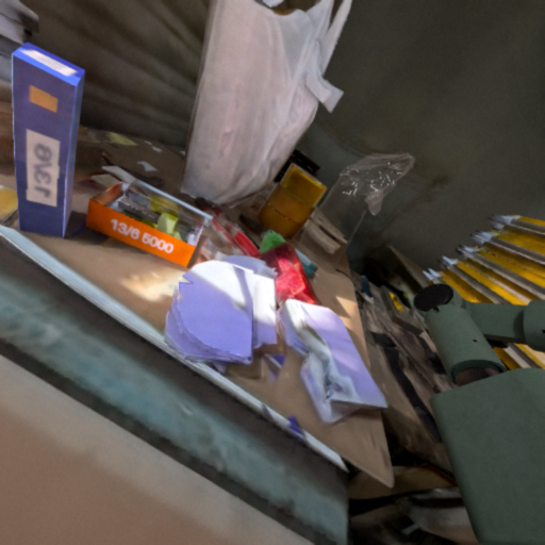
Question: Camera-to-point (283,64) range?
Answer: 10.7 inches

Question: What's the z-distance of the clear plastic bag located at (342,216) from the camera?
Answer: 13.1 inches

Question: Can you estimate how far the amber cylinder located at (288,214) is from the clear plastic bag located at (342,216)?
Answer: 4.4 inches

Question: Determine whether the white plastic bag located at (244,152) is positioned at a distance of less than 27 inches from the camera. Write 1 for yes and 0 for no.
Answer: 1

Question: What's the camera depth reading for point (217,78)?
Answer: 10.4 inches

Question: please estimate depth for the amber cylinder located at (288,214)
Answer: 16.1 inches

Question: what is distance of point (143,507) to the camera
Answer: 2.6 inches

